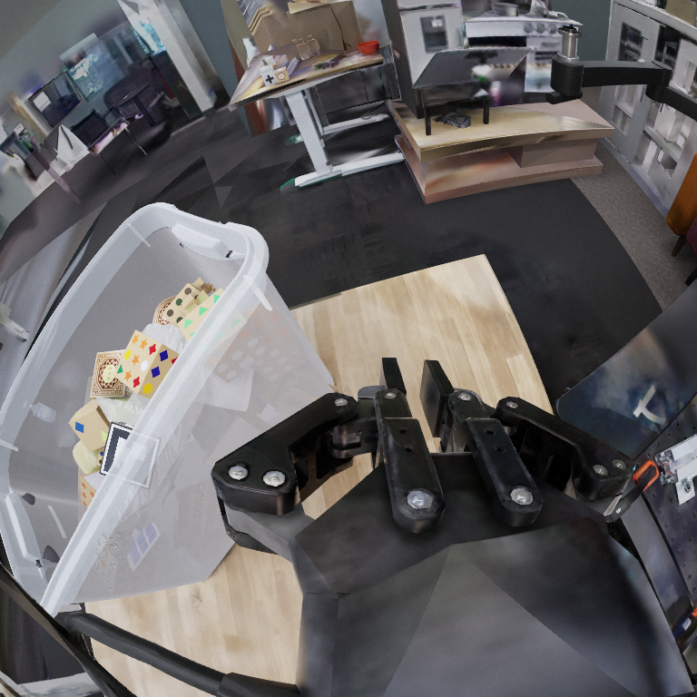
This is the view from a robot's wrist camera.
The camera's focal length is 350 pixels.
**Question:** If you measured straight from the spot at pixel (412, 33) to the spot at pixel (407, 269) with a ruler, what would you get? Answer in a sentence.
**Answer:** Measured point to point, the spot at pixel (412, 33) and the spot at pixel (407, 269) are 110.4 centimeters apart.

**Question:** Give me the depth of the spot at pixel (407, 269). Answer in a sentence.
**Answer:** The photo places the spot at pixel (407, 269) at a depth of 148.4 centimeters.

**Question:** From the camera, how far is the spot at pixel (584, 232)? Answer in a sentence.
**Answer:** Relative to the camera, the spot at pixel (584, 232) sits at a depth of 134.7 centimeters.

**Question:** Is the spot at pixel (412, 33) nearer the camera than the spot at pixel (542, 518), or is it the reverse? Answer in a sentence.
**Answer:** For the spot at pixel (412, 33) versus the spot at pixel (542, 518), closer to the camera is the spot at pixel (542, 518).

**Question:** In this photo, does the spot at pixel (378, 312) lie less than 38 centimeters from the point the shot was taken from?
**Answer:** nope

**Question:** Between the spot at pixel (474, 490) and the spot at pixel (514, 210), which is further from where the shot was taken? Answer in a sentence.
**Answer:** Between the spot at pixel (514, 210) and the spot at pixel (474, 490), the one lying at greater depth is the spot at pixel (514, 210).

